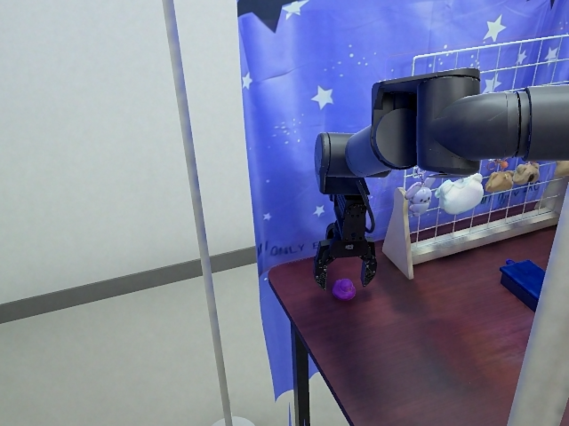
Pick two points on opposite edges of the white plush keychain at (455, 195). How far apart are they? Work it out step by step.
Actual size: about 10.0 cm
Endpoints: (439, 200), (483, 189)
Apparent size = sqrt((483 - 439)^2 + (200 - 189)^2) = 45 px
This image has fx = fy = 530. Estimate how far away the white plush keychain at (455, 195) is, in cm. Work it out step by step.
Depth = focal length * actual size / apparent size = 530 * 10.0 / 45 = 117.8 cm
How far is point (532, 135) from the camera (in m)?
0.571
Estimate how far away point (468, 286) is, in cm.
115.0
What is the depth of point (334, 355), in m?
0.991
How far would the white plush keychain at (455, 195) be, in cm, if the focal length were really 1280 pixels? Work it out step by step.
Depth = focal length * actual size / apparent size = 1280 * 10.0 / 45 = 284.4 cm
